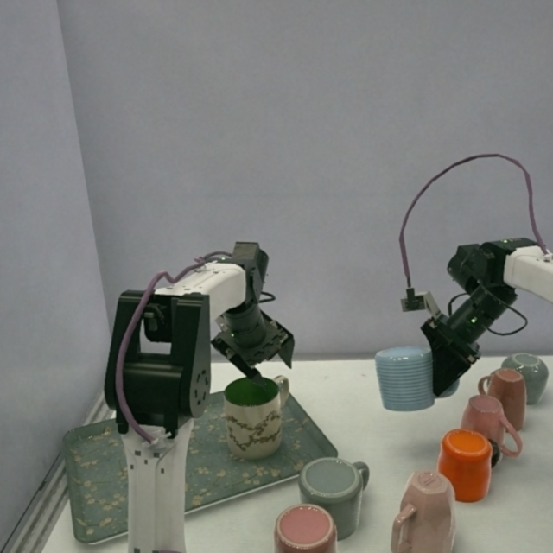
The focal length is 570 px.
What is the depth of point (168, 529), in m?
0.581
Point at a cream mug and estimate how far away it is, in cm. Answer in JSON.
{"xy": [263, 429], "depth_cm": 100.1}
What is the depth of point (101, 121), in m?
1.180
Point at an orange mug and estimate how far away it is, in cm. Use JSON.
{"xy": [462, 471], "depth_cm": 91.0}
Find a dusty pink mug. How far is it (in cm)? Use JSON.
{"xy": [430, 523], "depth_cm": 79.1}
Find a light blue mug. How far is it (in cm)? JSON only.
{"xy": [398, 371], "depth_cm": 92.2}
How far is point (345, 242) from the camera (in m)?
1.286
